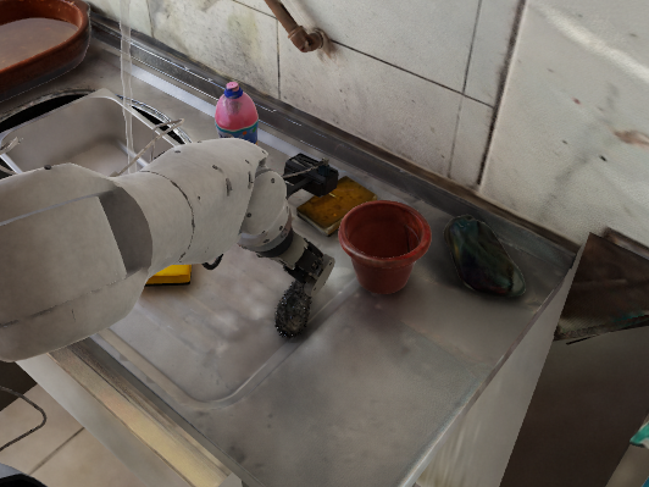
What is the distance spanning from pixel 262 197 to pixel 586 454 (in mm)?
809

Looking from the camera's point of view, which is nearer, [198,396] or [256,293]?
[198,396]

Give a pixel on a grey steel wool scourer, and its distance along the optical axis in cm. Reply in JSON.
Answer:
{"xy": [284, 319], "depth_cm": 94.4}

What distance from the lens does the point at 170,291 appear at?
3.320 feet

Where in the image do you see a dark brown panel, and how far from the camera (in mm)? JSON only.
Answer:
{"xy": [636, 315], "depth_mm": 951}

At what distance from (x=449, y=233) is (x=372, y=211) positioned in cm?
13.3

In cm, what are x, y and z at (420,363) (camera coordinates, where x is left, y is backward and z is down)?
(-12.6, -91.6, 15.7)

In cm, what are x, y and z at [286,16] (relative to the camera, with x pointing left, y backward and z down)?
(6.2, -109.2, -36.3)

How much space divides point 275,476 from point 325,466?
0.195 ft

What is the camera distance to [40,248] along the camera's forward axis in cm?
40.7

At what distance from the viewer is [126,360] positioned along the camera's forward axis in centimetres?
91.1

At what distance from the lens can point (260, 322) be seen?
0.973 metres

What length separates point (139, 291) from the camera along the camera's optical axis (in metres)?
0.467

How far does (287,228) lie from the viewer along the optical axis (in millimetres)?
807

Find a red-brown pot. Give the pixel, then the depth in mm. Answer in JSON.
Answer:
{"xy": [380, 253], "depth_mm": 1045}

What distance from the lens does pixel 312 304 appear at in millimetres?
998

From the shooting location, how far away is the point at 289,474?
803mm

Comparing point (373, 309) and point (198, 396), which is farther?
point (373, 309)

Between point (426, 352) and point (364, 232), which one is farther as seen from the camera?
point (364, 232)

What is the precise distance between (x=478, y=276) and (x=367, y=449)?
1.031 feet
